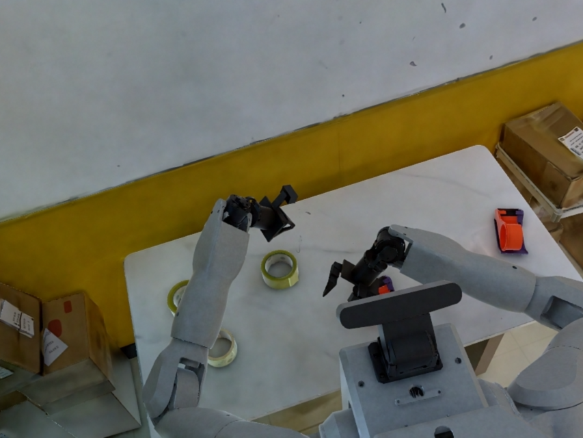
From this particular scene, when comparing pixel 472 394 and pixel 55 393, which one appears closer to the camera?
pixel 472 394

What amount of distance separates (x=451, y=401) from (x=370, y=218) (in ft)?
3.11

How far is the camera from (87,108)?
136.4cm

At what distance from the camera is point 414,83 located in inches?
65.82

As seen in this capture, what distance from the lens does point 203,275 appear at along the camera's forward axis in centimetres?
125.8

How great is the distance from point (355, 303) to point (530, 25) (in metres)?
1.24

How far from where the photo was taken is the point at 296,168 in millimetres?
1787

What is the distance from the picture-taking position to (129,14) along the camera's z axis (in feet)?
4.00

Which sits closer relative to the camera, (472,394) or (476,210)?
(472,394)

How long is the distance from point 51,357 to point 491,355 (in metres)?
1.47

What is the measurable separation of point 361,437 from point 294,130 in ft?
3.36

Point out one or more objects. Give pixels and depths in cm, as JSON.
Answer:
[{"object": "pale green tape roll", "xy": [219, 363], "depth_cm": 146.5}, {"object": "yellow tape roll", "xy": [287, 256], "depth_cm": 161.4}]

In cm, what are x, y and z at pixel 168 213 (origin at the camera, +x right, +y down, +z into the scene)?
(-37.9, -1.6, 174.8)

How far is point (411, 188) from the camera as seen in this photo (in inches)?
69.64

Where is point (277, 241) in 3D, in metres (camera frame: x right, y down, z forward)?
(-0.041, 0.068, 1.698)

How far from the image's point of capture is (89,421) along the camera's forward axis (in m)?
2.00

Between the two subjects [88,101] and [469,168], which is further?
[469,168]

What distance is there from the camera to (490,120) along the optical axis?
75.97 inches
